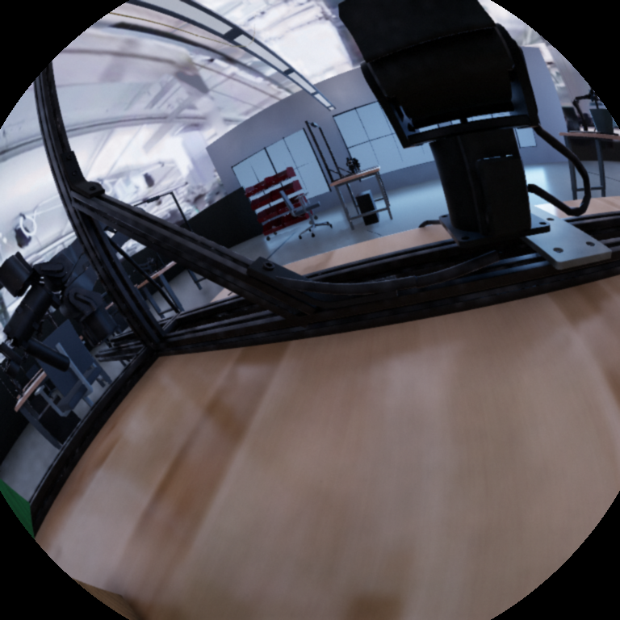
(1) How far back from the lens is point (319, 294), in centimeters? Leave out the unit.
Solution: 16.2
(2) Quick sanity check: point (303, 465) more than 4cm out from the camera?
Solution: Yes
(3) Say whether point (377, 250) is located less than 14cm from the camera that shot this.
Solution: No
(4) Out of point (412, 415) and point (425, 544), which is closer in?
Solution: point (425, 544)
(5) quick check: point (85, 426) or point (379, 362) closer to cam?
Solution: point (379, 362)
